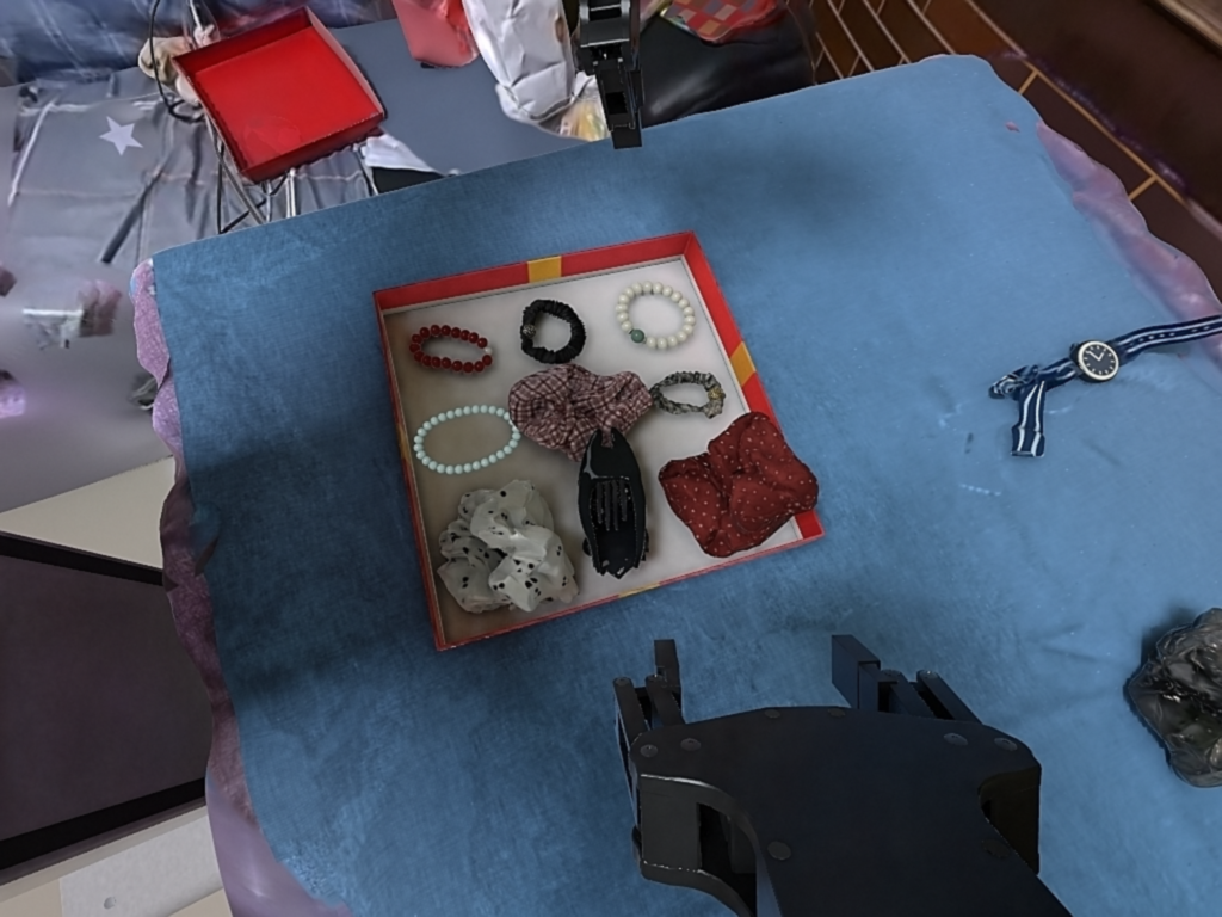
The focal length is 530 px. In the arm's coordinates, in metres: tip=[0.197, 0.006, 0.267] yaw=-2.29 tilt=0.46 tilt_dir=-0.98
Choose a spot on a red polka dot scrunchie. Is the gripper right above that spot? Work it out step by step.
Red polka dot scrunchie: at (717, 508)
Where the gripper would land: (665, 665)
Error right in the image ≈ 0.036 m
Error up in the image ≈ 0.098 m
Image right, in the arm's axes = (cos(yaw), sin(yaw)) = (cos(-2.29), sin(-2.29)) = (-0.659, -0.752)
Image up, in the arm's axes = (-sin(yaw), cos(yaw)) = (0.752, -0.659)
Move = error right × image right + error up × image up = 0.036 × (-0.659, -0.752) + 0.098 × (0.752, -0.659) = (0.050, -0.092) m
Goal = tip + move = (0.197, 0.006) + (0.050, -0.092) = (0.247, -0.086) m
Length of the move = √(0.050² + (-0.092)²) = 0.105 m
Lined up (within 0.02 m)? 0.105 ≥ 0.02, so no
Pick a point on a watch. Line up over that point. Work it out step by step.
Watch: at (1031, 393)
Where the gripper would land: (665, 665)
Error right in the image ≈ 0.321 m
Error up in the image ≈ 0.203 m
Image right, in the arm's axes = (cos(yaw), sin(yaw)) = (cos(-2.29), sin(-2.29)) = (-0.659, -0.752)
Image up, in the arm's axes = (-sin(yaw), cos(yaw)) = (0.752, -0.659)
Move = error right × image right + error up × image up = 0.321 × (-0.659, -0.752) + 0.203 × (0.752, -0.659) = (-0.059, -0.375) m
Goal = tip + move = (0.197, 0.006) + (-0.059, -0.375) = (0.138, -0.369) m
Length of the move = √((-0.059)² + (-0.375)²) = 0.380 m
Lined up to begin with (within 0.02 m)? 0.380 ≥ 0.02, so no
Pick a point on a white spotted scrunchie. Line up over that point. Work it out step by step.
White spotted scrunchie: at (482, 551)
Where the gripper would land: (665, 665)
Error right in the image ≈ -0.119 m
Error up in the image ≈ 0.070 m
Image right, in the arm's axes = (cos(yaw), sin(yaw)) = (cos(-2.29), sin(-2.29)) = (-0.659, -0.752)
Image up, in the arm's axes = (-sin(yaw), cos(yaw)) = (0.752, -0.659)
Move = error right × image right + error up × image up = -0.119 × (-0.659, -0.752) + 0.070 × (0.752, -0.659) = (0.131, 0.043) m
Goal = tip + move = (0.197, 0.006) + (0.131, 0.043) = (0.328, 0.049) m
Length of the move = √(0.131² + 0.043²) = 0.138 m
Lined up to begin with (within 0.02 m)? 0.138 ≥ 0.02, so no
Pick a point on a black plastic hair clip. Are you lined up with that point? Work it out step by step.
Black plastic hair clip: at (615, 545)
Where the gripper would land: (665, 665)
Error right in the image ≈ -0.033 m
Error up in the image ≈ 0.076 m
Image right, in the arm's axes = (cos(yaw), sin(yaw)) = (cos(-2.29), sin(-2.29)) = (-0.659, -0.752)
Image up, in the arm's axes = (-sin(yaw), cos(yaw)) = (0.752, -0.659)
Move = error right × image right + error up × image up = -0.033 × (-0.659, -0.752) + 0.076 × (0.752, -0.659) = (0.079, -0.025) m
Goal = tip + move = (0.197, 0.006) + (0.079, -0.025) = (0.276, -0.019) m
Length of the move = √(0.079² + (-0.025)²) = 0.083 m
Lined up (within 0.02 m)? 0.083 ≥ 0.02, so no
